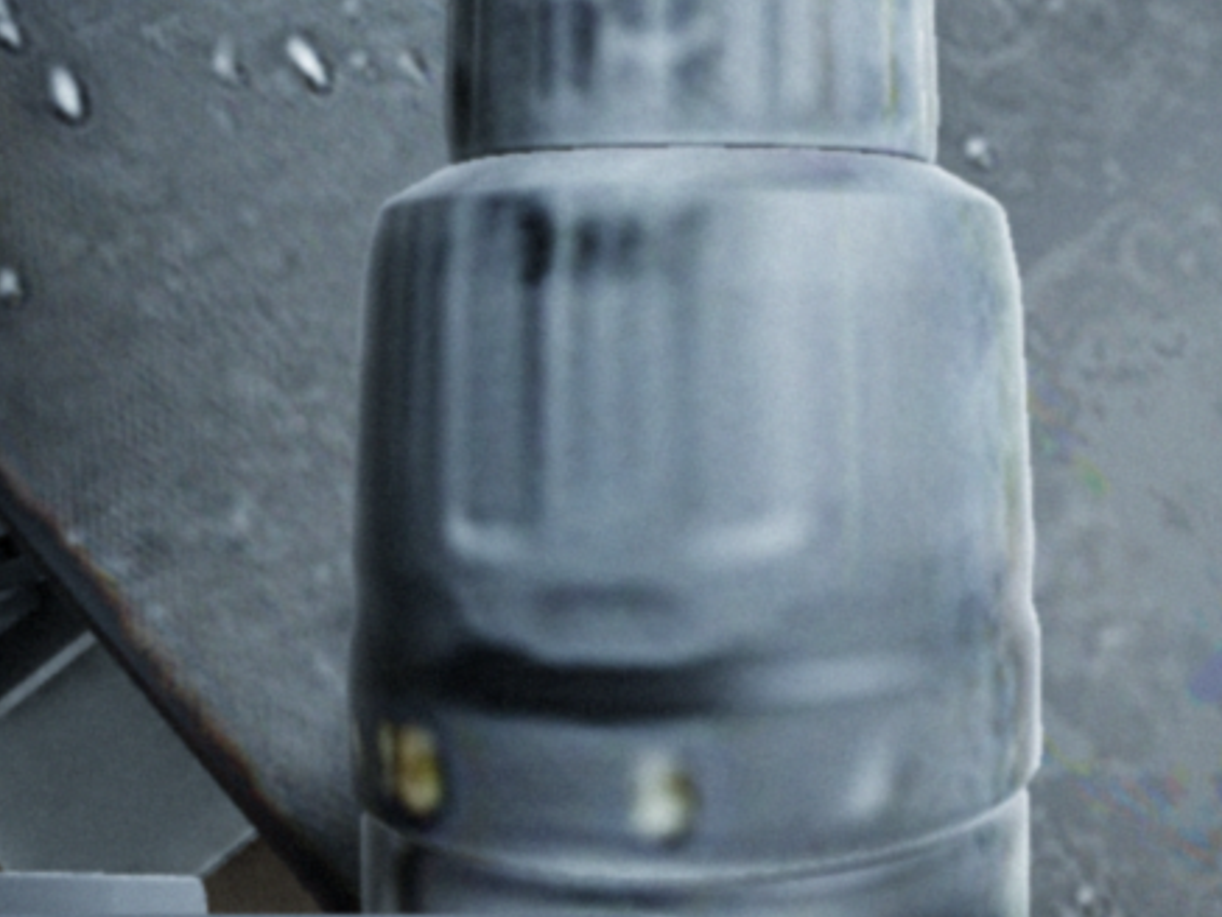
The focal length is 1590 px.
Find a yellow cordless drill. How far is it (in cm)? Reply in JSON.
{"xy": [756, 504], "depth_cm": 9.7}
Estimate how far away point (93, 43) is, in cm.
31.0
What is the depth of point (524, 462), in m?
0.098
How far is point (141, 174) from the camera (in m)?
0.310
